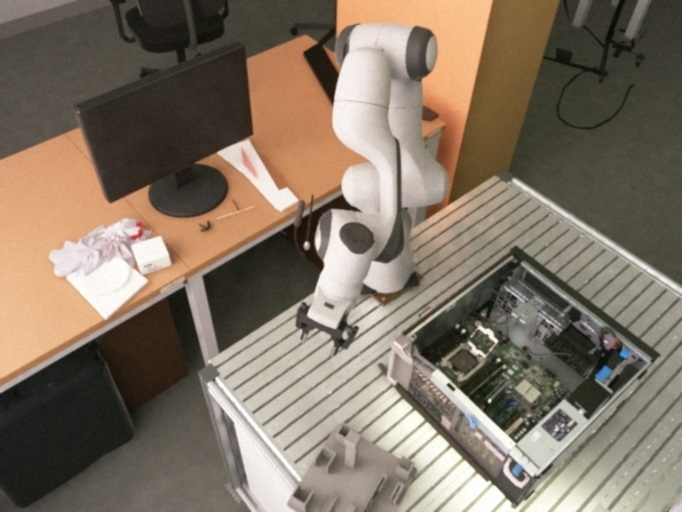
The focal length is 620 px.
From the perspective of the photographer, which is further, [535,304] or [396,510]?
[535,304]

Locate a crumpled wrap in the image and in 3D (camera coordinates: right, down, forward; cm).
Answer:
(110, 250), at (-68.9, -1.7, 184.9)

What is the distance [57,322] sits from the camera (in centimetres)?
172.5

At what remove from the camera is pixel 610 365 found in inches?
55.01

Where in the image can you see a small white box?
(154,255)

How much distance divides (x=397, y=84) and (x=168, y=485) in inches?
63.35

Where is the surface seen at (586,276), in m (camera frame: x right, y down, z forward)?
(0.706, 0.057, 1.778)

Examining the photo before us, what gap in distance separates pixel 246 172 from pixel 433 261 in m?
0.759

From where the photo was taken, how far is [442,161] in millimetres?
2708

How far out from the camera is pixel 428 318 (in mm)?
1452

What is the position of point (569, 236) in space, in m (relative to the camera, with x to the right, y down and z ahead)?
(0.695, -0.058, 1.880)

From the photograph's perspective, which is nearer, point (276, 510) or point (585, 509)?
point (585, 509)

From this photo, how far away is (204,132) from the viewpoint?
77.26 inches

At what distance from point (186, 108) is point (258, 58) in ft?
2.946

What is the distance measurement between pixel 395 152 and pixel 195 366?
1.566 metres

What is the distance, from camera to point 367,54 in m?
1.182

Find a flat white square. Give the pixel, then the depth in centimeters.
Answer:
(99, 284), 179.2 centimeters

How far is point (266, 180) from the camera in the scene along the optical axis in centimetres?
212.5

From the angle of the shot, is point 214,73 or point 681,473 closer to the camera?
point 681,473

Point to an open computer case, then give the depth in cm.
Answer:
[447,366], 154.3 cm

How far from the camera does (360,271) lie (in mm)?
1168
